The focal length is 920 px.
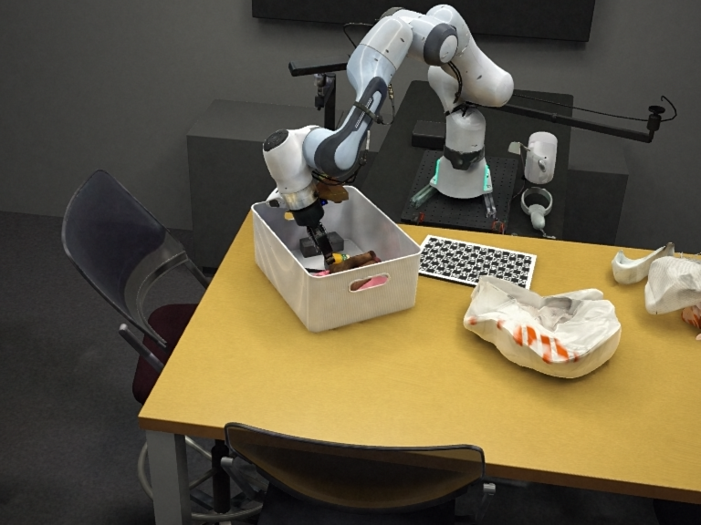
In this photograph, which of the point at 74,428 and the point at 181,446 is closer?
the point at 181,446

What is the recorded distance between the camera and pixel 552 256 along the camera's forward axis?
242.4cm

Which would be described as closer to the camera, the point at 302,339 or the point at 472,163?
the point at 302,339

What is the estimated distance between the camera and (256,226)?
2.266 meters

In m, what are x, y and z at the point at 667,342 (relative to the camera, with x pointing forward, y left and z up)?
(2.106, -0.727, -0.183)

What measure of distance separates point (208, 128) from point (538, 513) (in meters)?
2.032

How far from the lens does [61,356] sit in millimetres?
3635

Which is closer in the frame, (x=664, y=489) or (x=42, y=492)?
(x=664, y=489)

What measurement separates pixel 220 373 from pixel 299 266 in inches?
11.65

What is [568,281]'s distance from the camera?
2.321 meters

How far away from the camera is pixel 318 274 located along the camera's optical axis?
2.181 m

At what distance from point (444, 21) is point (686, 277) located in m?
0.856

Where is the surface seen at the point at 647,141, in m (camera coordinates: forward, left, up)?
(2.541, -0.822, 0.335)

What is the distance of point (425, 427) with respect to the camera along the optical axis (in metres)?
1.830

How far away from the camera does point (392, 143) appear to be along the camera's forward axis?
3095 mm

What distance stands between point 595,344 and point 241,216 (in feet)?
7.602

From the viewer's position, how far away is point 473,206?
2718mm
